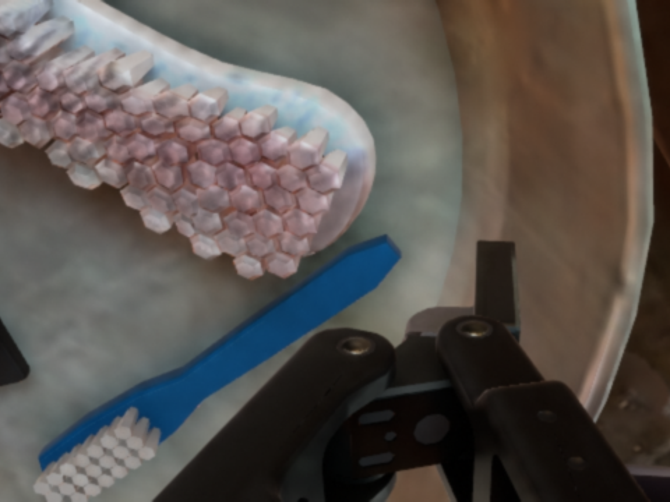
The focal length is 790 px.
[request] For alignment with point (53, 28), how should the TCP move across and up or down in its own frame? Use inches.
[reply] Left 5.7 in, up 1.8 in
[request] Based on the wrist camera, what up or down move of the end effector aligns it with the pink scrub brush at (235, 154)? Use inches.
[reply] Up 0.6 in
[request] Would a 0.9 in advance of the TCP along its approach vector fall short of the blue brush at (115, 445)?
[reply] Yes
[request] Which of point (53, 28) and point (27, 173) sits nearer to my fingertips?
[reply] Point (53, 28)
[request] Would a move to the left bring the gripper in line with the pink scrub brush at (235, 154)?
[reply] Yes
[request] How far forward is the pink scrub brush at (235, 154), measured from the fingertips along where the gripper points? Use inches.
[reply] 1.7 in
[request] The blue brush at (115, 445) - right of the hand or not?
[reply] No
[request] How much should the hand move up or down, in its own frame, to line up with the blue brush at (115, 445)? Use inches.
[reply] Down 3.7 in
